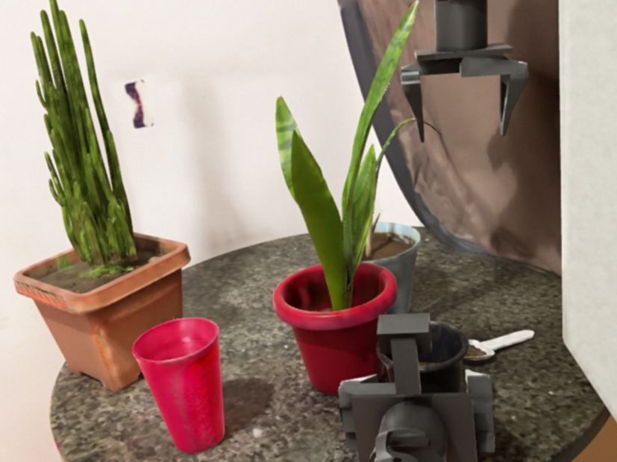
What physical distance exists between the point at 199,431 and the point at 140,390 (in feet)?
0.587

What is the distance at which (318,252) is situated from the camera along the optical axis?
0.752 metres

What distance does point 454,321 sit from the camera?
0.921 meters

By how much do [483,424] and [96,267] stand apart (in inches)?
21.59

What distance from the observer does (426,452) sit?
51.3 cm

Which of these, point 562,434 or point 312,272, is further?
point 312,272

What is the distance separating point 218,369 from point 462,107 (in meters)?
0.553

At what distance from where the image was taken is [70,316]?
0.848m

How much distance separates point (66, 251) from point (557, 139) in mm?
682

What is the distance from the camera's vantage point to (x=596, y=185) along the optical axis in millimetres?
307

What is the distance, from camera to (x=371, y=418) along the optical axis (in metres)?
0.589

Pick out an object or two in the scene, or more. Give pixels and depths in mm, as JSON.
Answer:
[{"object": "green snake plant", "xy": [311, 190], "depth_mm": 685}, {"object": "square terracotta pot", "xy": [80, 316], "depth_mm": 827}, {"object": "white scoop", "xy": [487, 347], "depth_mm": 827}]

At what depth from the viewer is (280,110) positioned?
0.788 metres

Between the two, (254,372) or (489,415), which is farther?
(254,372)

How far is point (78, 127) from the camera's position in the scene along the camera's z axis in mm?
812

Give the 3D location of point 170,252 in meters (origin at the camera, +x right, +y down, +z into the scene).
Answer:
(-0.178, 0.028, 0.884)

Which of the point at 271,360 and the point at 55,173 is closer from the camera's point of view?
the point at 55,173

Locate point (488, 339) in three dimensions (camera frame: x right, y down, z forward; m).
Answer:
(0.230, 0.139, 0.867)
